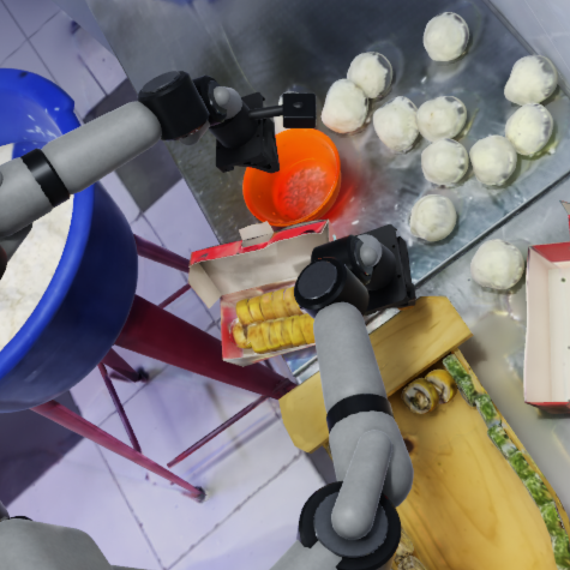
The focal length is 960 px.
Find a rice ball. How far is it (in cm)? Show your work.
Pixel: (495, 261)
Opposite edges: (473, 256), (523, 273)
Size in pixels = √((523 - 473)² + (273 - 256)²) = 53 px
True size ≈ 7.1 cm
Distance = focal length · true size / size in pixels = 960 · 7.1 / 53 = 128.6 cm
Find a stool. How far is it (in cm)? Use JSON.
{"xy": [156, 324], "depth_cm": 179.2}
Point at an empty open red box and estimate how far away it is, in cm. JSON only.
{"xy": [555, 379], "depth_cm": 126.2}
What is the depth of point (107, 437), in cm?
192.1
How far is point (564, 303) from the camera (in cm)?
129.3
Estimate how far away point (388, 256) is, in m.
1.138
